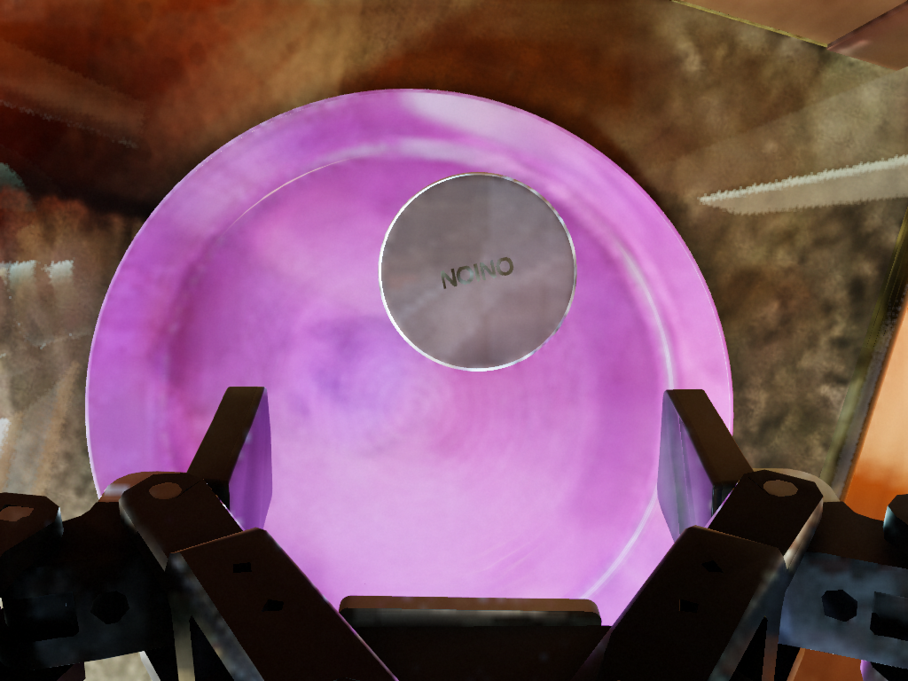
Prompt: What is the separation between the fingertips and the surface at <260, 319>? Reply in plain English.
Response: 145 mm away.

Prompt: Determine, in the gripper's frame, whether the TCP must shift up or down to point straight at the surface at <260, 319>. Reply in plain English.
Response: The gripper should go down.

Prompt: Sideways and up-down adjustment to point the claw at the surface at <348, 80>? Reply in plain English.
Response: About 34 mm left and 44 mm up.

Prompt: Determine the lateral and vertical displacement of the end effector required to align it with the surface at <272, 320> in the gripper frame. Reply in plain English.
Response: Shift 58 mm left and 24 mm down.

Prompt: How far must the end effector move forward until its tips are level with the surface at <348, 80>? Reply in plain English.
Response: Estimated 150 mm.

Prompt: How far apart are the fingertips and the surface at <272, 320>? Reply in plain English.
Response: Looks like 143 mm.

